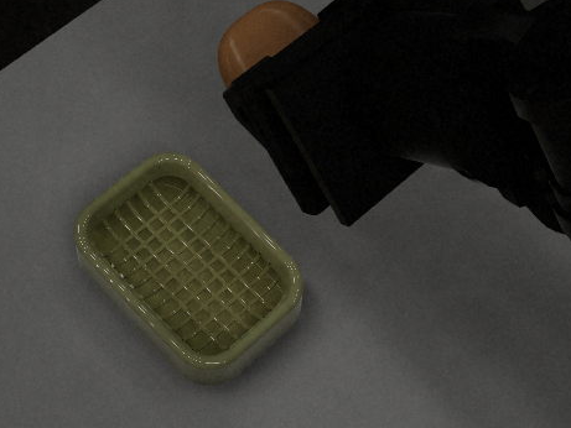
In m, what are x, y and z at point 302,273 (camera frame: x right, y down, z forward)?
(0.010, 0.035, 0.711)

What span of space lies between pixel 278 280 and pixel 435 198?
4.61 inches

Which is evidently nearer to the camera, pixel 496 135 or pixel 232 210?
pixel 496 135

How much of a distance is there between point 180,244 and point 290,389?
0.353ft

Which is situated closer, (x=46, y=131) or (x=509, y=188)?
(x=509, y=188)

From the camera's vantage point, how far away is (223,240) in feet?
2.345

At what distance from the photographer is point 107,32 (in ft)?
2.522

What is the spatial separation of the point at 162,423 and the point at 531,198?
0.316m

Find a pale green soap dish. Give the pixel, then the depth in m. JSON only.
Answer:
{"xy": [185, 286], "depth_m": 0.687}

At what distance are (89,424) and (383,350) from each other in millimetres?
170

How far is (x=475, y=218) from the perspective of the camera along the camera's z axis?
73.2 cm

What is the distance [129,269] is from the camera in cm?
70.4

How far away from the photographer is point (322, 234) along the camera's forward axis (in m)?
0.722

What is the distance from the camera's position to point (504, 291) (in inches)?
28.10

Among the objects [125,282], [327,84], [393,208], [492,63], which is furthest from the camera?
[393,208]

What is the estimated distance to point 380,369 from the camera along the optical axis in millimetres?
690

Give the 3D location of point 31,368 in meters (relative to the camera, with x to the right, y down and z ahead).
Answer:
(-0.141, 0.086, 0.680)

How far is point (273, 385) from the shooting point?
26.90 inches
